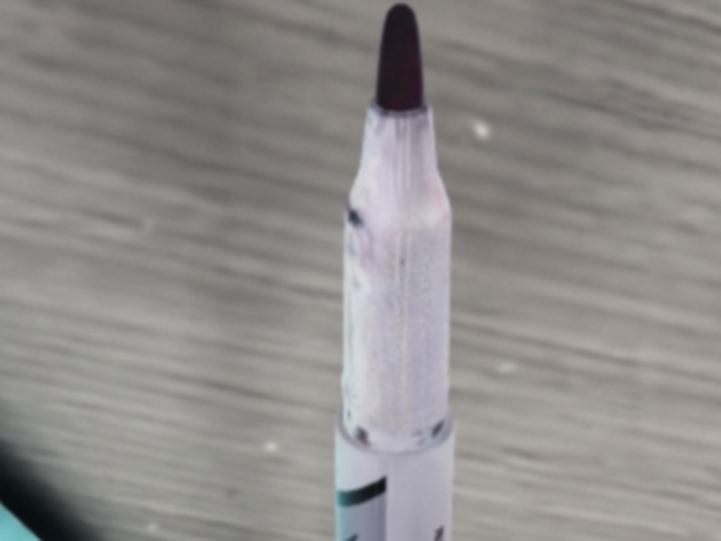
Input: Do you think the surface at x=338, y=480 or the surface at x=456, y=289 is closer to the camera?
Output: The surface at x=338, y=480, by the look of it.
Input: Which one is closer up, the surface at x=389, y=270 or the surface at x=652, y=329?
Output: The surface at x=389, y=270, I think.
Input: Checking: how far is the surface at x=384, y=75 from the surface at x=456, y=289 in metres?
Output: Estimated: 0.076 m.
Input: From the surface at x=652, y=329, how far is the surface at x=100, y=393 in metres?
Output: Around 0.072 m.
